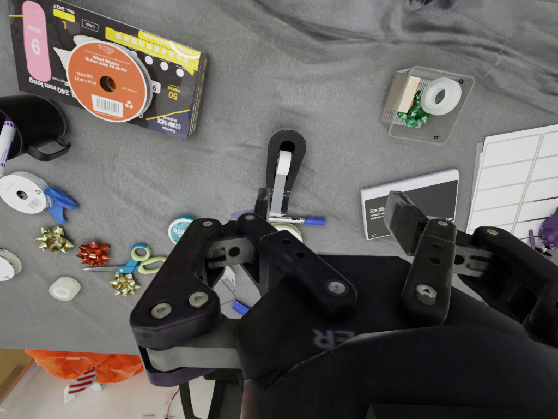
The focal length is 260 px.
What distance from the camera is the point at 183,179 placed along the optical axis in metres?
0.518

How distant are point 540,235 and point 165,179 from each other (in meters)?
0.842

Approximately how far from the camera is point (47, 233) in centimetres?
55.7

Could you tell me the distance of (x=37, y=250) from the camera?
58.9cm

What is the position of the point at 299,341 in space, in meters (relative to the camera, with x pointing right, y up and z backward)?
(0.005, -0.034, -0.067)

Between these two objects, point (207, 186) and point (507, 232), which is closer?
point (507, 232)

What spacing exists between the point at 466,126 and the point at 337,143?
0.241 metres

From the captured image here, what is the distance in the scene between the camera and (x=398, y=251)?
0.625m

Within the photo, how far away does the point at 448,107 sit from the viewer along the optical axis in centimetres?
39.9

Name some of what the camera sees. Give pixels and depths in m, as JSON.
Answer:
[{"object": "clear box", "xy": [394, 125], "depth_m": 0.462}, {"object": "orange-red ribbon spool", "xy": [109, 106], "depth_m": 0.367}]

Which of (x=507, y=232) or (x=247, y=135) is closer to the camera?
(x=507, y=232)

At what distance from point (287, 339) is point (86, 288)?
77.2 centimetres

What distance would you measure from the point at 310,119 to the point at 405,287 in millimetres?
434

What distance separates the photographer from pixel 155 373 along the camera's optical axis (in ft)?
0.249

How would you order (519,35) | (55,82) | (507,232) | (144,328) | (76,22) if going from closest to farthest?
(144,328)
(507,232)
(76,22)
(55,82)
(519,35)

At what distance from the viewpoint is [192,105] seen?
1.307 feet

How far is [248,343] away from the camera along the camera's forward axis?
6.7cm

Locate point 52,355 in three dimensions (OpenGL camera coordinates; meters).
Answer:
(-1.181, -0.760, -1.360)
